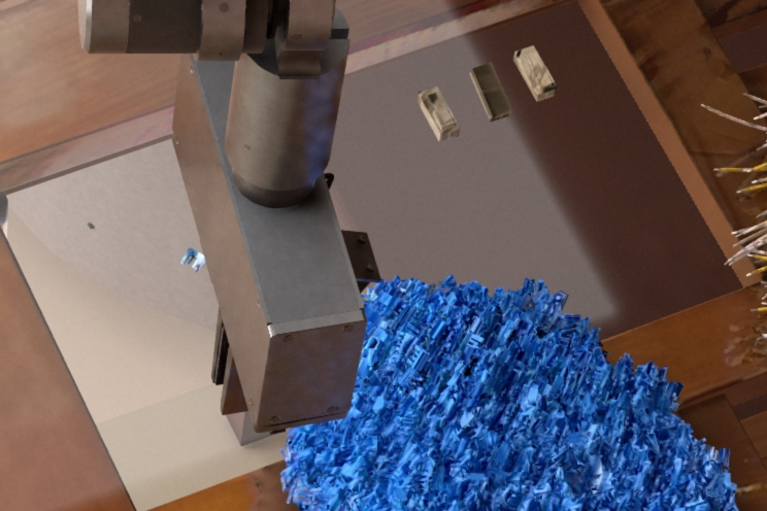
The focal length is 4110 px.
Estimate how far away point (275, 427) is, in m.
1.840
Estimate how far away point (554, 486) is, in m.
1.991
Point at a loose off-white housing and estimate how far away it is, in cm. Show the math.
Location: (430, 103)
Opposite edges: (425, 89), (451, 138)
Apparent span = √((451 − 425)² + (138 − 89)²) = 55 px
Real span ≈ 2.9 cm
Distance = focal length × real span ÷ apparent span = 4110 × 2.9 ÷ 55 = 216.7 cm
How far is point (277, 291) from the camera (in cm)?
178.4
